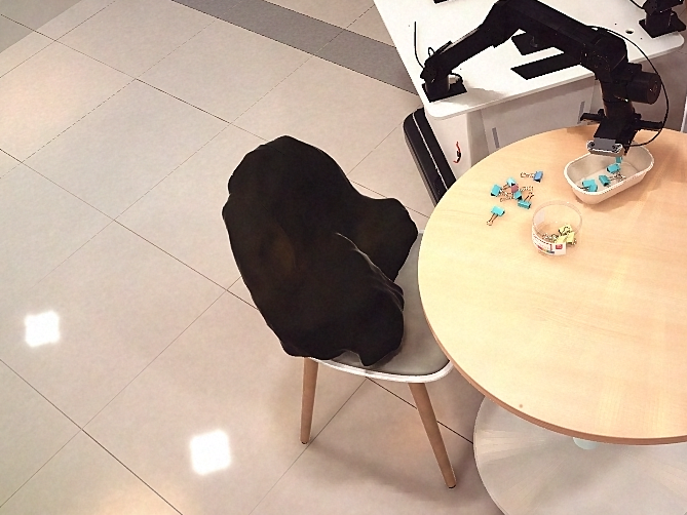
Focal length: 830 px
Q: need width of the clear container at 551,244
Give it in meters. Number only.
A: 0.10
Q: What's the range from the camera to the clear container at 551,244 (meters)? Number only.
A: 1.65
